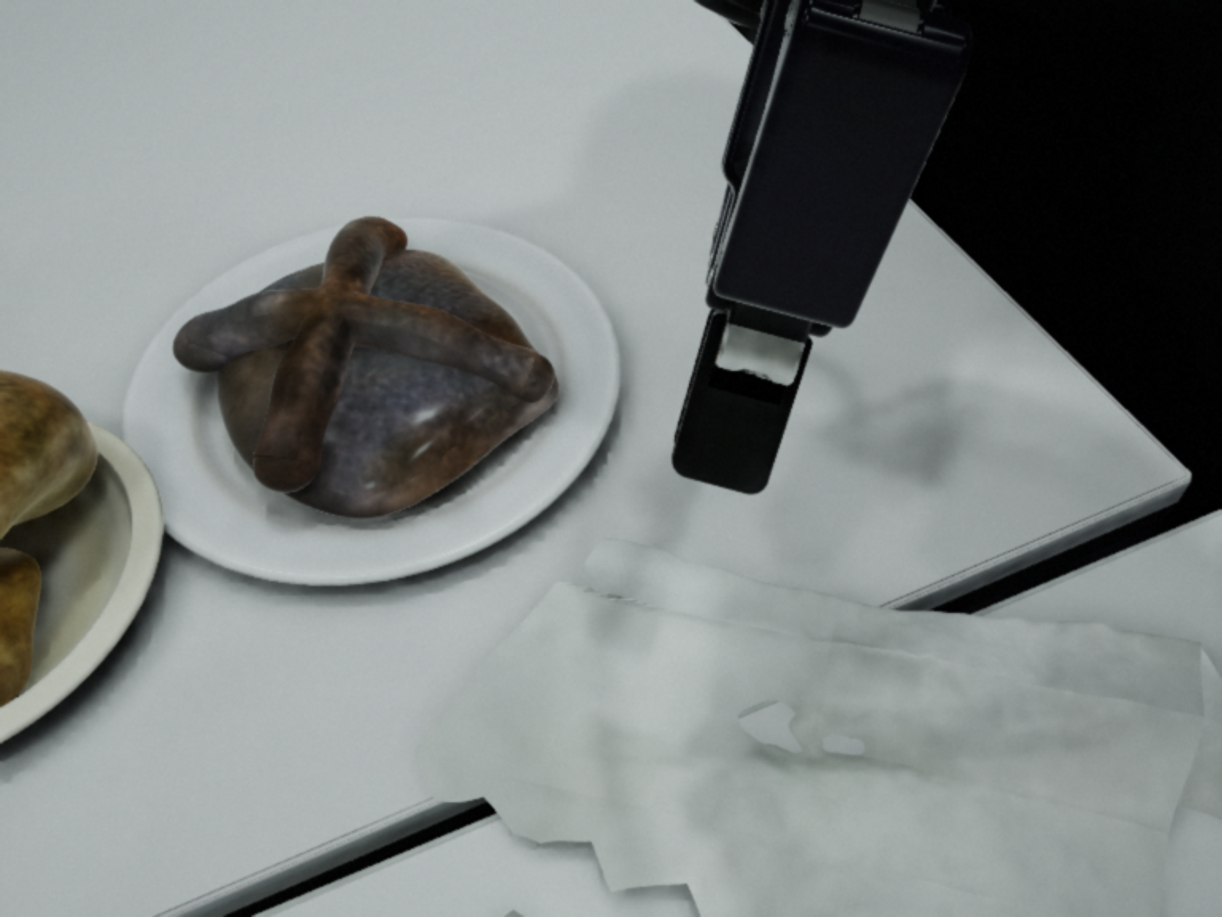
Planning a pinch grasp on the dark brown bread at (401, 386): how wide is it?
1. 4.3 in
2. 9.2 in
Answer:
1
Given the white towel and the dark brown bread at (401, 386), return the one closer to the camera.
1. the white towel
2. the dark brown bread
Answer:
1
